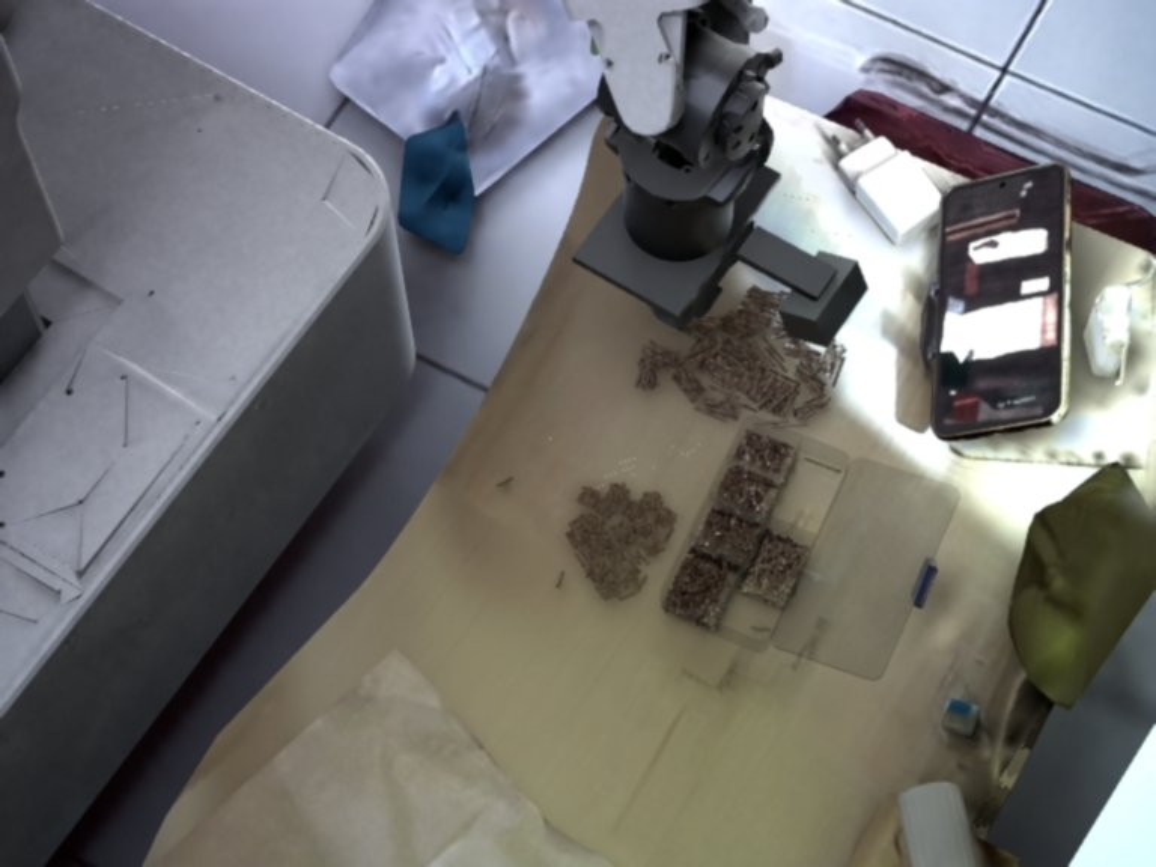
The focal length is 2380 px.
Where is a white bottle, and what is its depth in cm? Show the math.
Location: (926, 813)
Edge pixels: (903, 835), (967, 821)
Size in the image = sqrt((967 - 903)^2 + (835 - 821)^2) = 66 px
Actual size: about 3.2 cm
Distance = focal length * actual size / size in the image = 2380 * 3.2 / 66 = 115.4 cm
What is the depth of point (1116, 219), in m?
1.529
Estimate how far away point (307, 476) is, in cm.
145.9
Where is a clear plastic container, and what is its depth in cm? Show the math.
Location: (837, 619)
Edge pixels: (697, 513), (926, 594)
Size in the image = sqrt((926 - 697)^2 + (594 - 513)^2) = 243 px
Actual size: about 13.6 cm
Distance = focal length * actual size / size in the image = 2380 * 13.6 / 243 = 133.2 cm
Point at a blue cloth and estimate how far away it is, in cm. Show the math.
Location: (422, 205)
Edge pixels: (400, 181), (473, 188)
Size in the image = sqrt((473 - 400)^2 + (188 - 181)^2) = 73 px
Actual size: about 5.1 cm
Distance = focal length * actual size / size in the image = 2380 * 5.1 / 73 = 166.3 cm
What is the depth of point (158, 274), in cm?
135.9
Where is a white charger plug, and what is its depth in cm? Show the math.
Location: (893, 176)
Edge pixels: (856, 199), (912, 157)
Size in the image = sqrt((912 - 856)^2 + (199 - 157)^2) = 70 px
Actual size: about 3.9 cm
Distance = focal length * actual size / size in the image = 2380 * 3.9 / 70 = 132.6 cm
